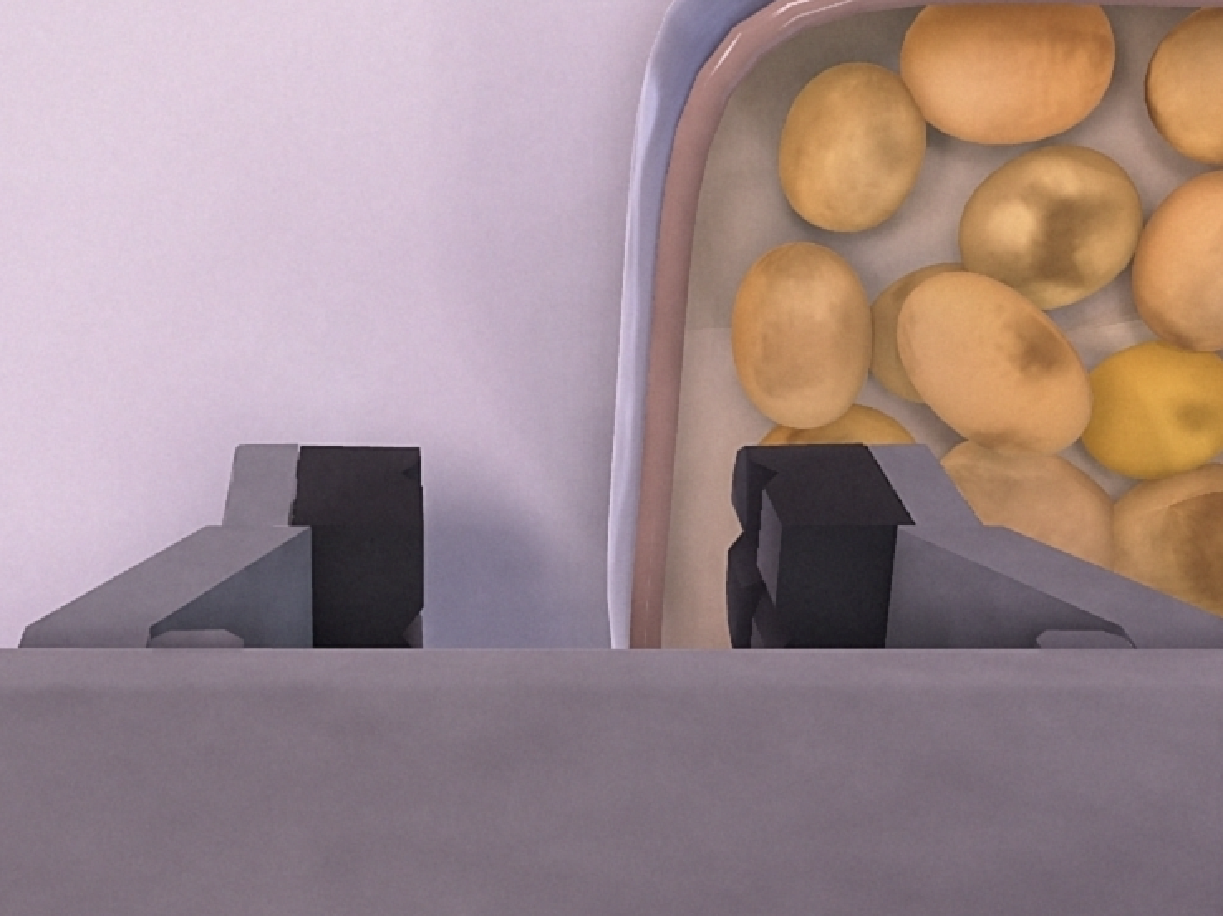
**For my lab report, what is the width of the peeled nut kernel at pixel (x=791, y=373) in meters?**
0.014m

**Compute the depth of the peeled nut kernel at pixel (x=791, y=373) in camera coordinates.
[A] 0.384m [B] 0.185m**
[B] 0.185m

